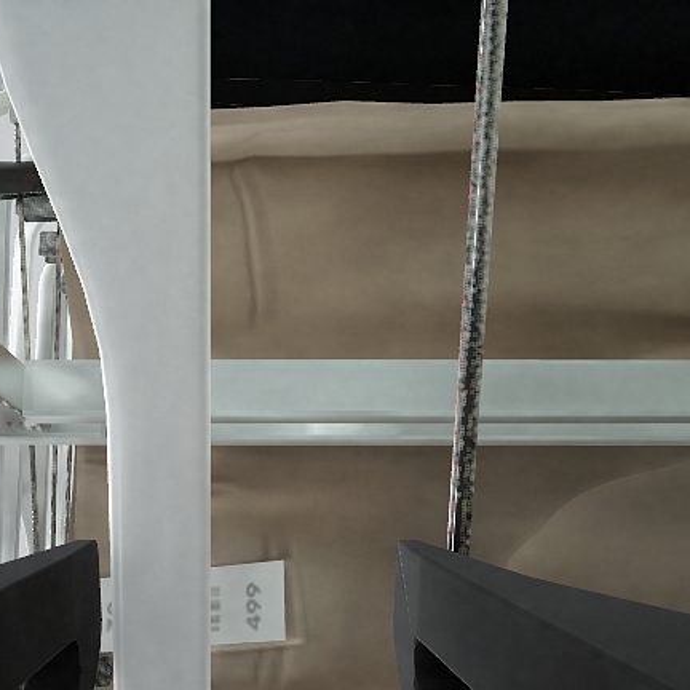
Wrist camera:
Prompt: How much approach distance remains between the fingertips and the spot at pixel (436, 109)? Round it. Tell me briefly.
Response: Approximately 43 cm.

Prompt: Give the horizontal offset in the image from the fingertips to the spot at pixel (104, 588). Round it. Tell me briefly.
Response: 8 cm left, more or less.

Prompt: How far left/right must the TCP travel to sit in line with the spot at pixel (649, 540)? Round it. Tell me briefly.
Response: Roughly 21 cm right for the spot at pixel (649, 540).

Prompt: Work out how much the end effector should move sideways and vertically to point at the spot at pixel (436, 109). Round it. Answer in a sentence.
Response: Shift it 10 cm right and 5 cm up.

Prompt: Project the fingertip-to-spot at pixel (104, 588) vector onto the approach axis: how long is it? Round it. Tell me briefly.
Response: Still 33 cm.

Prompt: How much more must the gripper move forward for its fingers to be level with the spot at pixel (649, 540)? Round it. Tell me briefly.
Response: About 34 cm.

